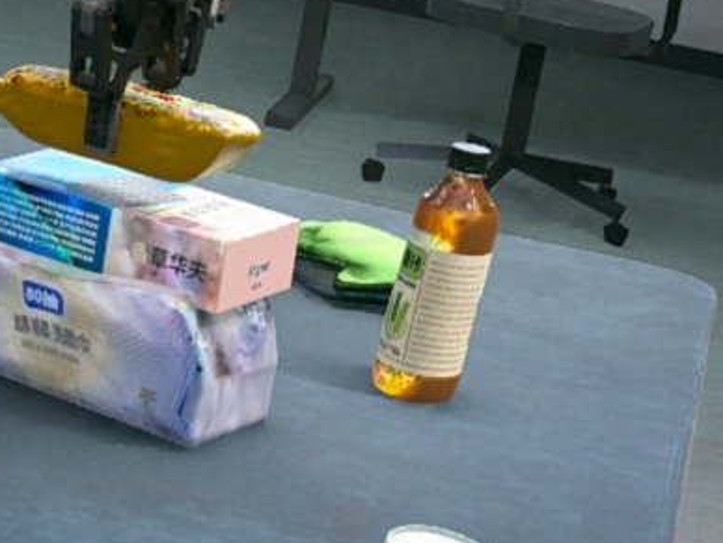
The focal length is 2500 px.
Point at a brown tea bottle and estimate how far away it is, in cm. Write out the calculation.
Location: (451, 284)
Edge pixels: (409, 400), (467, 173)
Span in pixels = √((467 - 409)² + (400 - 173)²) = 234 px
True span ≈ 17.3 cm
Depth = focal length · true span / span in pixels = 2500 · 17.3 / 234 = 184.8 cm
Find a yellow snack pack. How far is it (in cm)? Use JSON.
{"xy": [177, 144], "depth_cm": 162.4}
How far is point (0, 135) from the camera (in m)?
2.44
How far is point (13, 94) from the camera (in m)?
1.68
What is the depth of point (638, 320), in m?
2.19
